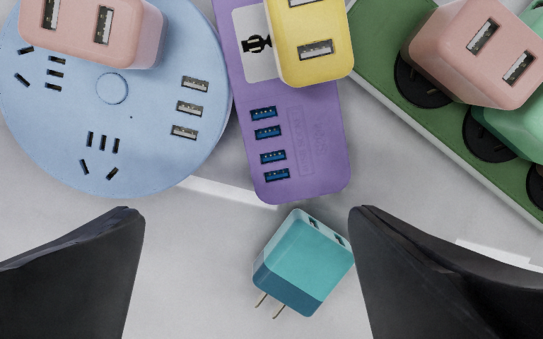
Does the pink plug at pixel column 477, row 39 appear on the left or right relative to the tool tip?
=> Right.
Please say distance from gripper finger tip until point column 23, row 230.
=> About 16.9 cm.
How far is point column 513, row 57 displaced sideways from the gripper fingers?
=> Right: 9.7 cm.
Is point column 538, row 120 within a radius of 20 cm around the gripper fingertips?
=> Yes.
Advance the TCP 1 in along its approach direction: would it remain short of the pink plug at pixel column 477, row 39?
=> Yes.
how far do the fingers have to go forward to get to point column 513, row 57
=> About 3.6 cm.
